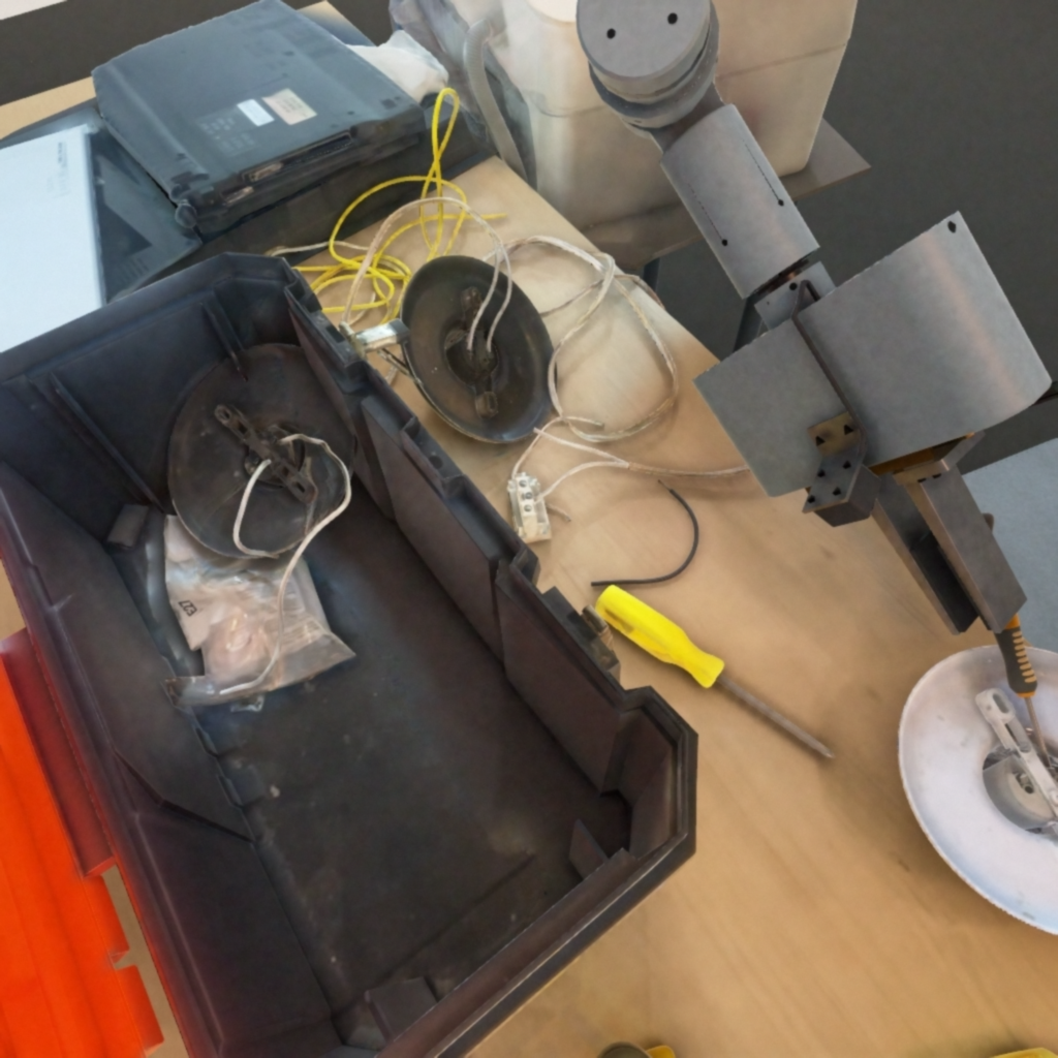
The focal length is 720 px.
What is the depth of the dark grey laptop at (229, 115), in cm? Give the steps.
Physical size ≈ 24.0 cm
Endpoints: (134, 158), (361, 56)
Size in the image = √((361 − 134)² + (158 − 56)²) = 249 px
Depth = focal length × physical size / size in the image = 720 × 24.0 / 249 = 69.4 cm
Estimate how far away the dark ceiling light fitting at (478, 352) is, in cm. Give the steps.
Physical size ≈ 14.4 cm
Endpoints: (432, 259), (522, 439)
Size in the image = √((522 − 432)² + (439 − 259)²) = 201 px
Depth = focal length × physical size / size in the image = 720 × 14.4 / 201 = 51.6 cm
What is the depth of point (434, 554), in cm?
45.5
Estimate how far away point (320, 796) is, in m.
0.420
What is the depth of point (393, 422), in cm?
39.7
